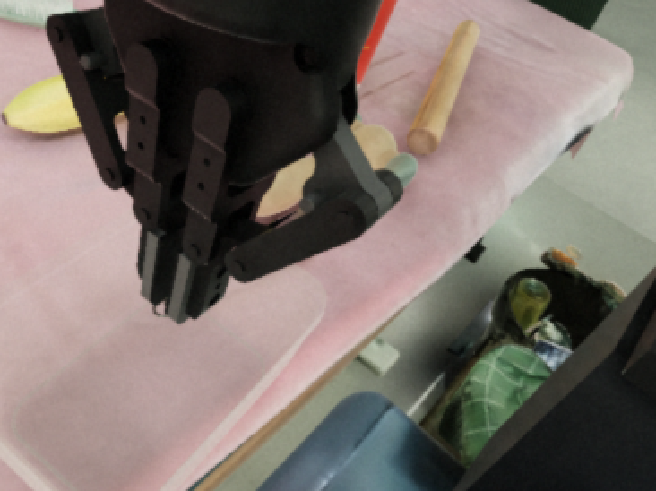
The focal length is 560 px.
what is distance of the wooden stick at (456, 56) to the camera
53.6 centimeters
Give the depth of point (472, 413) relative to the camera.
74.5 centimeters
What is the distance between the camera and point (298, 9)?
12.1 centimeters
